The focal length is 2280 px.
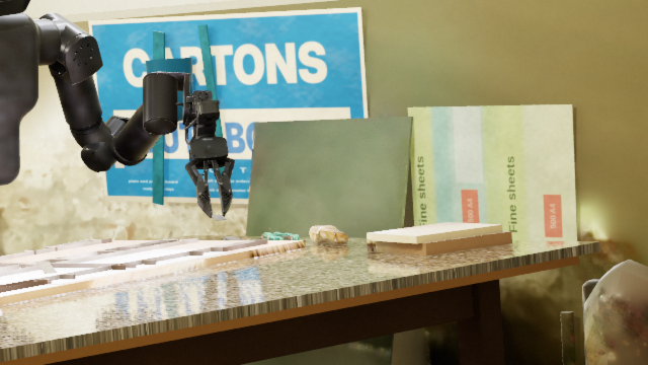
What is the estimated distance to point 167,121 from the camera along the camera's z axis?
4905 millimetres

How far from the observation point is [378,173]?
5047mm

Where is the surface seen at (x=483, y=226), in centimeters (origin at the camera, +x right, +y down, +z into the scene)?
(30.6, 8.4, 436.6)

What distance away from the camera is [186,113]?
4926 mm

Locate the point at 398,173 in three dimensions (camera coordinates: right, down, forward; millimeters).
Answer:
(164, -19, 5012)

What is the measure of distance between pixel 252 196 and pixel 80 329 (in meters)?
1.756

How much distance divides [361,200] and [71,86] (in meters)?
0.689

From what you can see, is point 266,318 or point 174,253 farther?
point 174,253

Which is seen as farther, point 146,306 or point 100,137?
point 100,137

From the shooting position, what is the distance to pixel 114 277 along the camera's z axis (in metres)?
4.168

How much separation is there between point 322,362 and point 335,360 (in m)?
0.037

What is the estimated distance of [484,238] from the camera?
14.252 ft

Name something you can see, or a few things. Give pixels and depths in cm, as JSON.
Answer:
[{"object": "brown lumpy block", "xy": [334, 234], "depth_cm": 460.5}, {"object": "board", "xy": [77, 271], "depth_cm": 420.9}]

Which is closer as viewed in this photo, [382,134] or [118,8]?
[382,134]

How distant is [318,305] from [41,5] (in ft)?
7.045

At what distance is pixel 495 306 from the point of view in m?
4.190

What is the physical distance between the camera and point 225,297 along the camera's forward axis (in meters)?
3.821

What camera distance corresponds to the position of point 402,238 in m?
4.306
